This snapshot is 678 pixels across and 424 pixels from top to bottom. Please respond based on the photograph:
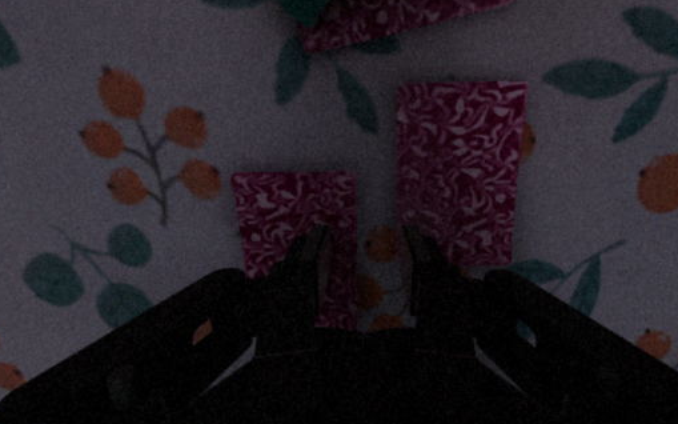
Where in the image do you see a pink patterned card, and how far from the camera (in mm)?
[472, 207], 168 mm

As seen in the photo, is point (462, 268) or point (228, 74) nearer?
point (228, 74)

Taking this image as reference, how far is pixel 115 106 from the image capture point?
16.7 cm

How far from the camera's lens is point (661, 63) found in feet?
0.472

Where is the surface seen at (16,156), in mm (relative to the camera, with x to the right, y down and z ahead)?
(-148, -26, 179)

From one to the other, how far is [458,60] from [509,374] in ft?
0.402

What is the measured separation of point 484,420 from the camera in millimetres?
61

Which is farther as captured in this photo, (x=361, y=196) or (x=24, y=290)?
(x=24, y=290)

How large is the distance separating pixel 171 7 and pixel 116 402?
146 millimetres

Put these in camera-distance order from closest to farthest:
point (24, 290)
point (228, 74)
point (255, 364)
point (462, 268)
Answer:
point (255, 364) < point (228, 74) < point (462, 268) < point (24, 290)

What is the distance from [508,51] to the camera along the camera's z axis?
5.79 inches

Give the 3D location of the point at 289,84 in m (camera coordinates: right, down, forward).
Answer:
(-0.021, -0.056, 0.159)

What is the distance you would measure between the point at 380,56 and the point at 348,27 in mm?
18

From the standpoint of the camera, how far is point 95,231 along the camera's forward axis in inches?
7.44

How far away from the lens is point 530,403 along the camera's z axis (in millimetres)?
64

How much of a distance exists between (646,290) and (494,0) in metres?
0.168

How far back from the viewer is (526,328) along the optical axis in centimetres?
19.2

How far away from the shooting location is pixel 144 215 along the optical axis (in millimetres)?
184
